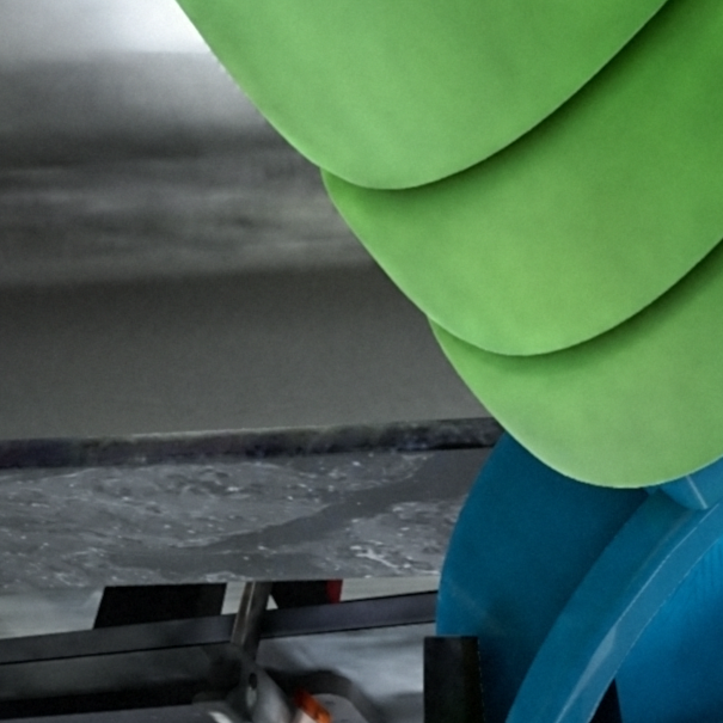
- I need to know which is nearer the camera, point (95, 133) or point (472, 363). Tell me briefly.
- Point (472, 363) is the nearer one.
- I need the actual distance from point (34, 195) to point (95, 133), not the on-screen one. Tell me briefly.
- 4.7 cm
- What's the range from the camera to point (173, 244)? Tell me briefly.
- 41.8 cm, roughly.
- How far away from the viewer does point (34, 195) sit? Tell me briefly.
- Close to 42.4 cm.
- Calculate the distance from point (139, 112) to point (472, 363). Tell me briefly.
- Straight line: 34.7 cm.
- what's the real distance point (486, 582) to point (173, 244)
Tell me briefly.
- About 32.8 cm.
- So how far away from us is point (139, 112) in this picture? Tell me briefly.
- Roughly 39.1 cm.
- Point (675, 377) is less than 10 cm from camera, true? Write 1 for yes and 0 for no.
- 1
